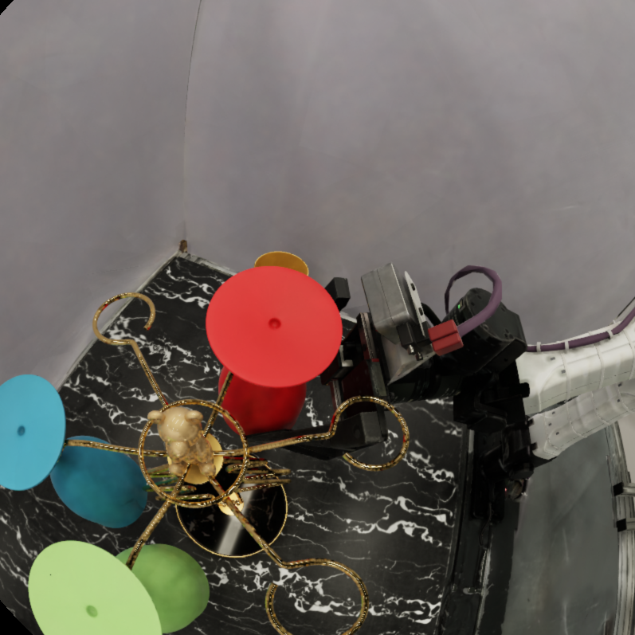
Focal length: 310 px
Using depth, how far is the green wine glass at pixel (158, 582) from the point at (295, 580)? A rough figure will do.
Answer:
10 in or so.
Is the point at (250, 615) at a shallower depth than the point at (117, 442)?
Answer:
Yes.
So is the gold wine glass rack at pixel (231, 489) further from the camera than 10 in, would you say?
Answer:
No.
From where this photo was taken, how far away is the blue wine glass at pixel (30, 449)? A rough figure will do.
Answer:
The blue wine glass at pixel (30, 449) sits about 5 in away.
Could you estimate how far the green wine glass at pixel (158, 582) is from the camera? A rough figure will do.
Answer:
The depth is 5 in.
